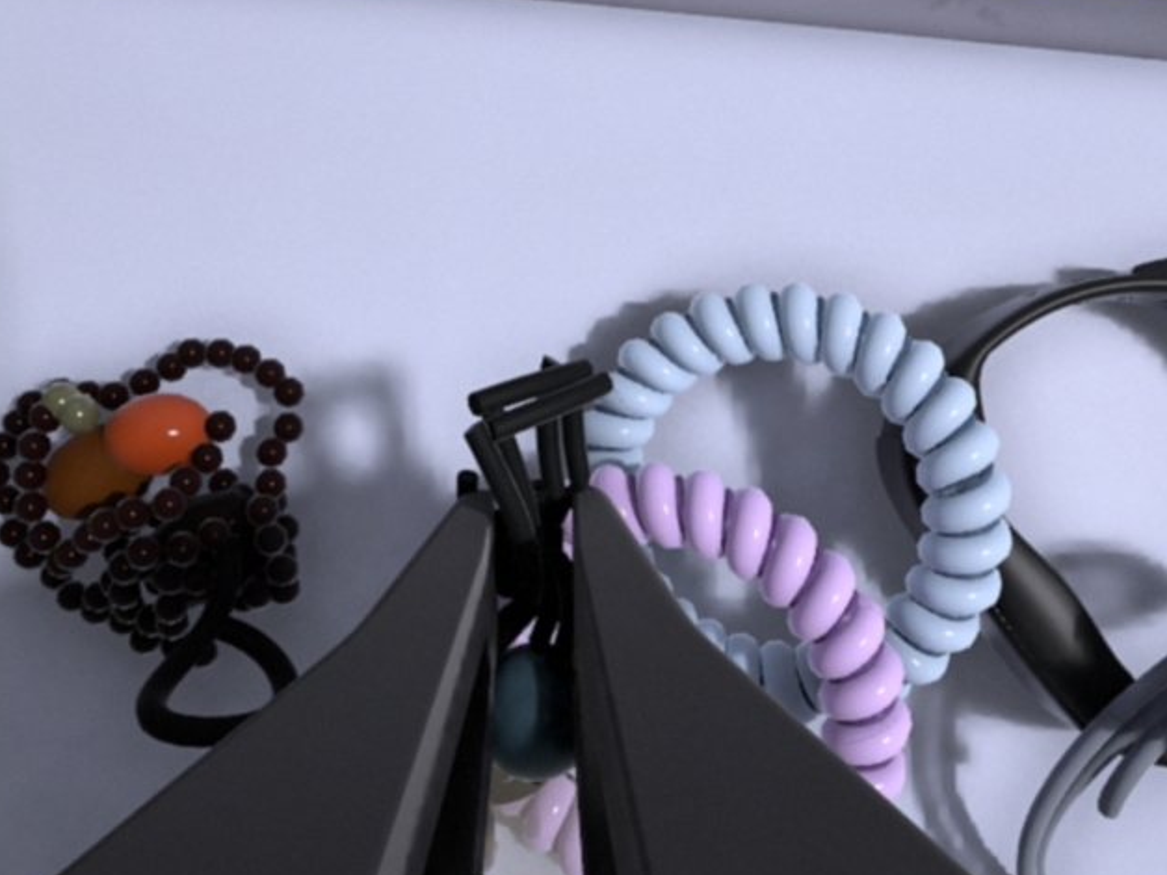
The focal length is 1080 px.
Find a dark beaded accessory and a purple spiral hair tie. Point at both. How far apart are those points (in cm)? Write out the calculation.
Dark beaded accessory: pixel (242, 552), depth ≈ 13.2 cm
Purple spiral hair tie: pixel (863, 662), depth ≈ 11.4 cm
Difference across the image ≈ 7.1 cm
Depth difference = 13.2 - 11.4 = 1.8 cm
Total distance = √(difference across the image² + depth difference²) = √(7.1² + 1.8²) = 7.3 cm
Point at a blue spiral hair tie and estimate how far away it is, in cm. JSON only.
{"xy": [794, 327], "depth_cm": 12.5}
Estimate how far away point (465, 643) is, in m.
0.083
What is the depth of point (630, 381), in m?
0.132
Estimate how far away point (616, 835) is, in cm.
6.5
